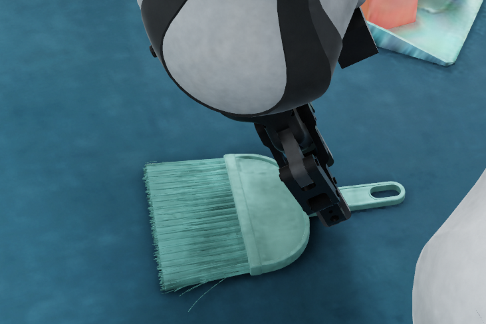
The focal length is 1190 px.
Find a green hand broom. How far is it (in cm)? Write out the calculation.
Pixel: (235, 213)
Edges: (154, 239), (309, 217)
Size in pixels = √((309 - 154)² + (239 - 217)²) = 157 px
True size ≈ 11.5 cm
Distance from the camera = focal length · true size / size in pixels = 1190 · 11.5 / 157 = 87.2 cm
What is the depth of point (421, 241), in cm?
88.4
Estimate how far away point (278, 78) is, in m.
0.574
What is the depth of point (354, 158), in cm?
94.0
